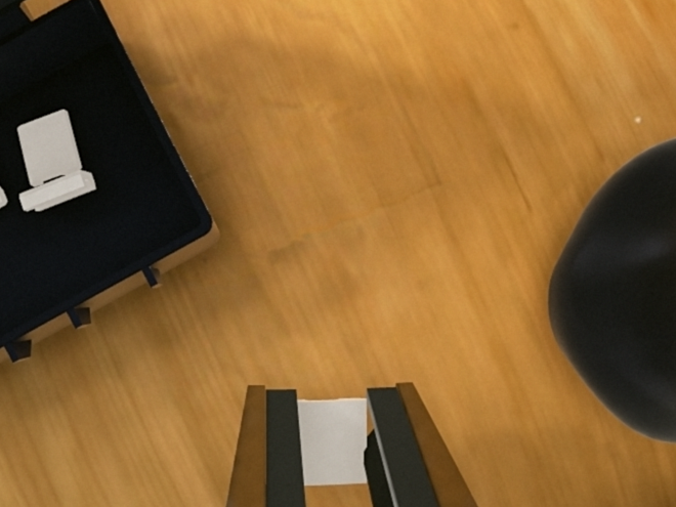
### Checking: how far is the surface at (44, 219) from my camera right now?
194 millimeters.

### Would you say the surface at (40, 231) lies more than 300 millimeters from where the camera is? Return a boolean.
False

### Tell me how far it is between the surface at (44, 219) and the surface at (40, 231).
5 millimeters.

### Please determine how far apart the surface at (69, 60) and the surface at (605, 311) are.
202 millimeters.

